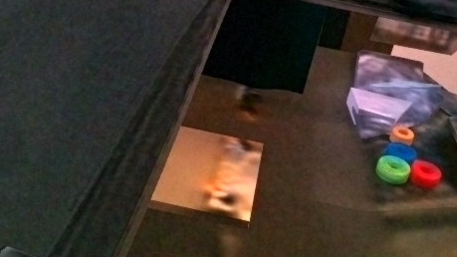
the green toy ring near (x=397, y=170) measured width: 3.7 cm.
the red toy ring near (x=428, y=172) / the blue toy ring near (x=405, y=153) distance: 3.4 cm.
